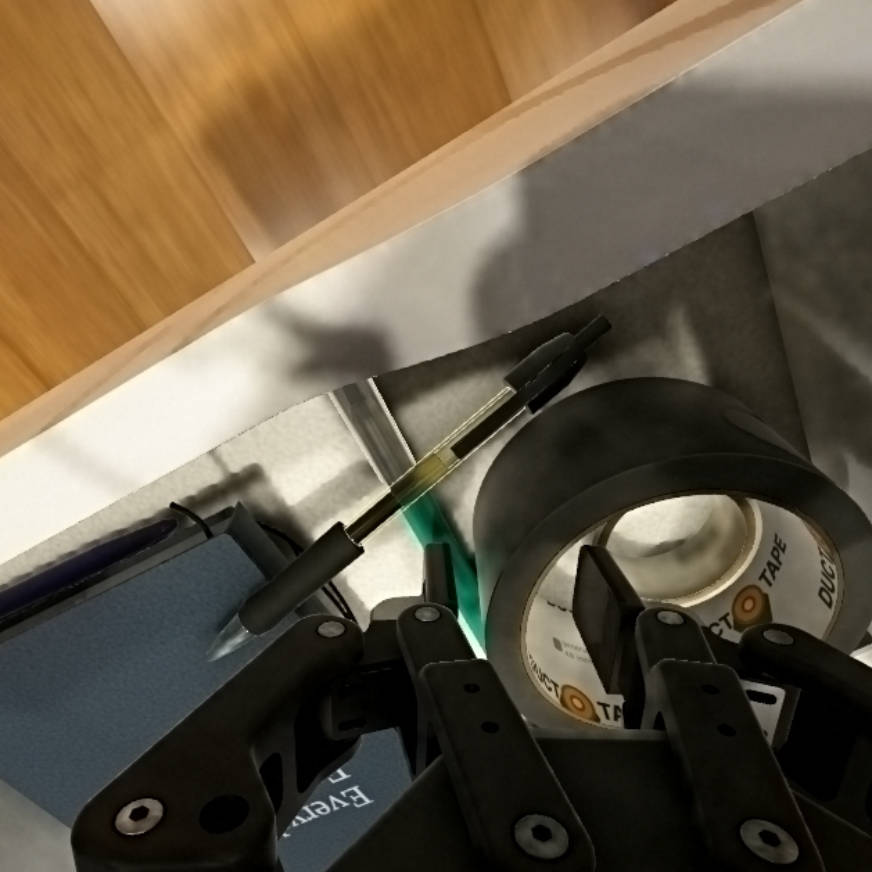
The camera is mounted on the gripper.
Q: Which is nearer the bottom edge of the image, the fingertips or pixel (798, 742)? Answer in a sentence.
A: Pixel (798, 742) is nearer the bottom of the image than the fingertips.
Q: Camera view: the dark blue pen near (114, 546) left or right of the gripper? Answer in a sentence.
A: Horizontally, the dark blue pen near (114, 546) is offset from the gripper to the left.
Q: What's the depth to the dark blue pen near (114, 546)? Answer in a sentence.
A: The camera sees the dark blue pen near (114, 546) at a depth of 20 centimeters.
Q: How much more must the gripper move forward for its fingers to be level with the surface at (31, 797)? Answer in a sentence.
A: Depth-wise, along the approach, the surface at (31, 797) lies in front of the fingers by 2 centimeters.
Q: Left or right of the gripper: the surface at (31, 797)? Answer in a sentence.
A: The side of the gripper that the surface at (31, 797) is on is the left.
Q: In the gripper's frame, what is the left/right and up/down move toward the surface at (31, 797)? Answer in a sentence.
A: To line the gripper up with the surface at (31, 797) in its own frame, it should move 16 centimeters to the left and 10 centimeters down.
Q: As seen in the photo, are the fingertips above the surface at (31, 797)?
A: Yes.
